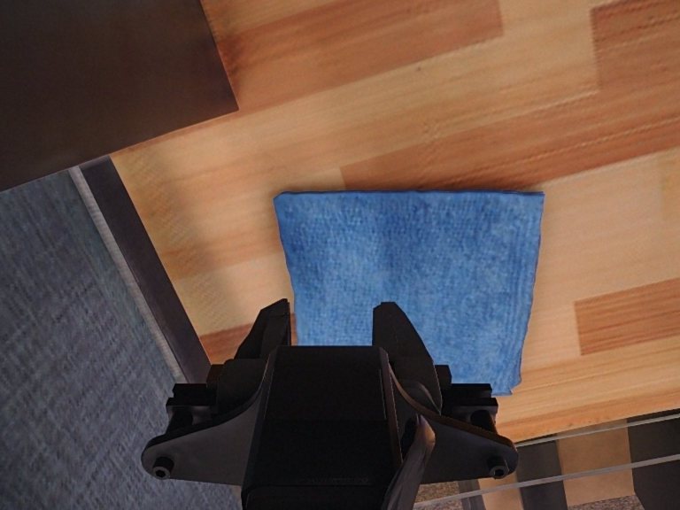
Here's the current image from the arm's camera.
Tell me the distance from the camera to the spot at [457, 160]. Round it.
That's 21 centimetres.

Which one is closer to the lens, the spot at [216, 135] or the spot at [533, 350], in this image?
The closer one is the spot at [216, 135].

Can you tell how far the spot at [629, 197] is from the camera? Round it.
21 centimetres from the camera.

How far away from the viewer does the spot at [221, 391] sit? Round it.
Estimated at 15 centimetres.

